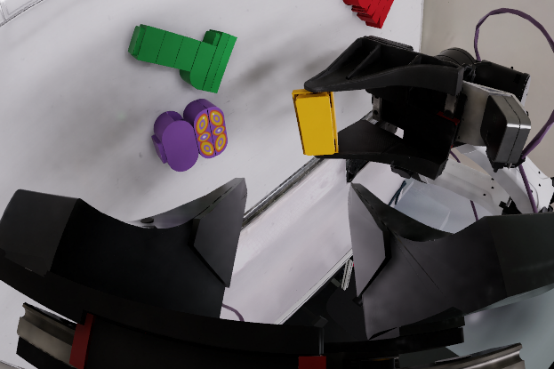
does the gripper's pointing line pass within 5 centimeters of the spot at pixel <327, 64>
=> No
does the gripper's pointing line pass within 2.5 centimeters of the yellow toy brick at <323, 124>
=> No
What's the camera depth reading for the purple toy brick at <212, 109>? Answer in a sentence.
=> The camera is 29.0 centimeters from the purple toy brick at <212, 109>.
how far is the green toy brick at <171, 46> in front of gripper along the direction its pointing
Answer in a sentence.
=> The green toy brick at <171, 46> is 13.7 centimeters ahead.
How far to the side of the end effector does the oval purple toy brick at <172, 147> lie? Answer in a sentence.
=> It's 14.0 centimeters to the left.
how far do the fingers have to go forward to get to the yellow toy brick at <323, 124>
Tell me briefly.
=> Approx. 8.5 centimeters.
